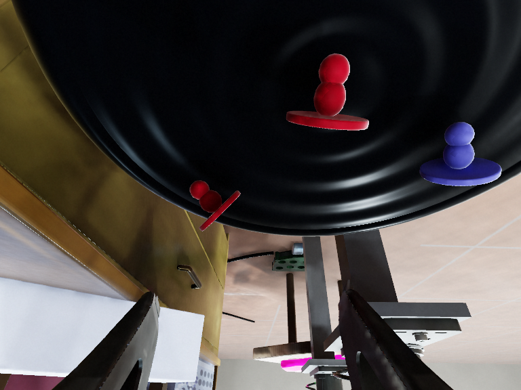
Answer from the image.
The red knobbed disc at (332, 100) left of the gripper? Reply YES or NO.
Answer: NO
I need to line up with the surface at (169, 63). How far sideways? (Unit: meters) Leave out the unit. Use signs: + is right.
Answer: -0.043
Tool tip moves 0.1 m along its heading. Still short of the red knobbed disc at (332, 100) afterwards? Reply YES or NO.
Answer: NO
